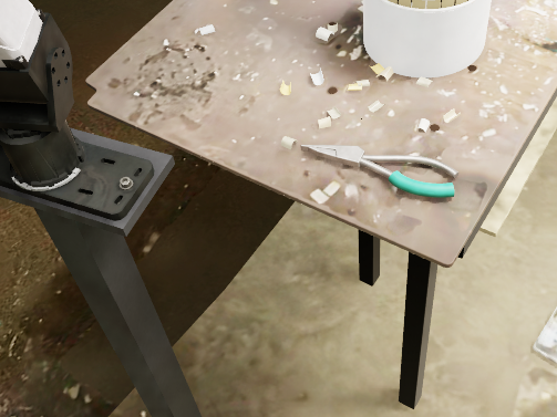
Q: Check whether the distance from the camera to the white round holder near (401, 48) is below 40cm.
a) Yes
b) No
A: b
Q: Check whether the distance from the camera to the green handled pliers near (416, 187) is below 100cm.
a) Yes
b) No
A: a
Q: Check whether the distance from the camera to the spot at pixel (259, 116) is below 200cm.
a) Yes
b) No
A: a
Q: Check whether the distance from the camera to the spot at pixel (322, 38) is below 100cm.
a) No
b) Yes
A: b
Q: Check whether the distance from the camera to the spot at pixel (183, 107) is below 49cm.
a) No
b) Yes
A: a
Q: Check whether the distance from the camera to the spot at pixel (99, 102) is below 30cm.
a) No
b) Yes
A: a
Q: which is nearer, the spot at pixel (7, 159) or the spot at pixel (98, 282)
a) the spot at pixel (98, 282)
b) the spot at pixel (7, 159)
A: b
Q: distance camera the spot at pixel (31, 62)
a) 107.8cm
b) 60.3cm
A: b
